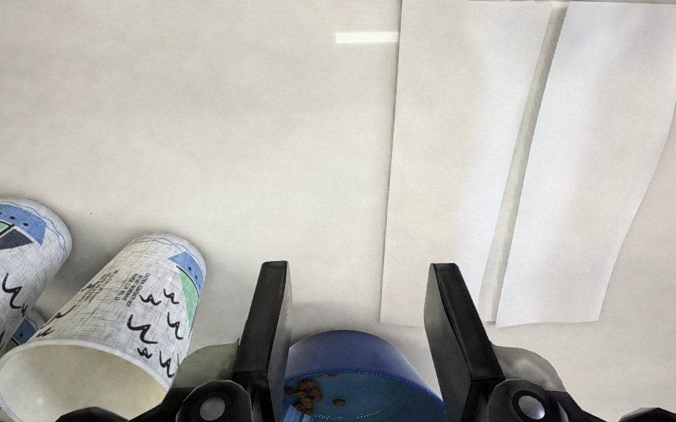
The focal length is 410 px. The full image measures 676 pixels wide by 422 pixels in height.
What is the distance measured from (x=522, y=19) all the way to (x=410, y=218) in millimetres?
134

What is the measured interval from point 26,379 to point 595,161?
35.8cm

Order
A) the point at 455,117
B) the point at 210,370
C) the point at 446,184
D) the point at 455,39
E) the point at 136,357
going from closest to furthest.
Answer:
1. the point at 210,370
2. the point at 136,357
3. the point at 455,39
4. the point at 455,117
5. the point at 446,184

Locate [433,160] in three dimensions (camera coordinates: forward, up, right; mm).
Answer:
(259, 32, 60)

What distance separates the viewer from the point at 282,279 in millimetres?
99

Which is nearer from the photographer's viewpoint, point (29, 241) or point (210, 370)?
point (210, 370)

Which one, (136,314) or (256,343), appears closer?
(256,343)

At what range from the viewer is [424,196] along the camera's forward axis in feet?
0.892

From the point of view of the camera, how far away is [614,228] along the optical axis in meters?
0.290

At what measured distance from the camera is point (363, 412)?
390 mm

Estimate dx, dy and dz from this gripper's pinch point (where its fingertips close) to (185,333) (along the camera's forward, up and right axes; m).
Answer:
(0.129, -0.052, -0.096)

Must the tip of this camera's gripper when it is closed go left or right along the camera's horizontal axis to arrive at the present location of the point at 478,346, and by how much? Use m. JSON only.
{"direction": "right", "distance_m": 0.023}

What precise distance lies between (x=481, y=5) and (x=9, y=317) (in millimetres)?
306

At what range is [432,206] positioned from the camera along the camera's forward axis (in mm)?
275

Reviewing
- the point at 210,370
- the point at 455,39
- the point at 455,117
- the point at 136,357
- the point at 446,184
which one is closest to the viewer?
the point at 210,370

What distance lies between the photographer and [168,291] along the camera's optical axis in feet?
0.797

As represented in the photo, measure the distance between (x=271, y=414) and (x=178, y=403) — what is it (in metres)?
0.018

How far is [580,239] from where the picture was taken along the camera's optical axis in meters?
0.294

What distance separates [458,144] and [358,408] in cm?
26.9

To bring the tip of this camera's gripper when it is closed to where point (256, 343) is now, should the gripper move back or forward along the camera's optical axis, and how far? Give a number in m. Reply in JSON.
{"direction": "back", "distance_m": 0.031}

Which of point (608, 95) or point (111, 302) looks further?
point (608, 95)

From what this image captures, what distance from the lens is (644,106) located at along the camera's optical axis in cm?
24.7

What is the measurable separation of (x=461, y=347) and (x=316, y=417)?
353mm

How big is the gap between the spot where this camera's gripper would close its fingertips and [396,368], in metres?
0.196

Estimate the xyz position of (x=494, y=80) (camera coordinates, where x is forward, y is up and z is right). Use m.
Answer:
(0.233, 0.075, 0.089)

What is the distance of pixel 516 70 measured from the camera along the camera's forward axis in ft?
0.759

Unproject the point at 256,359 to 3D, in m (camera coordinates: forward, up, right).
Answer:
(0.079, -0.029, -0.016)
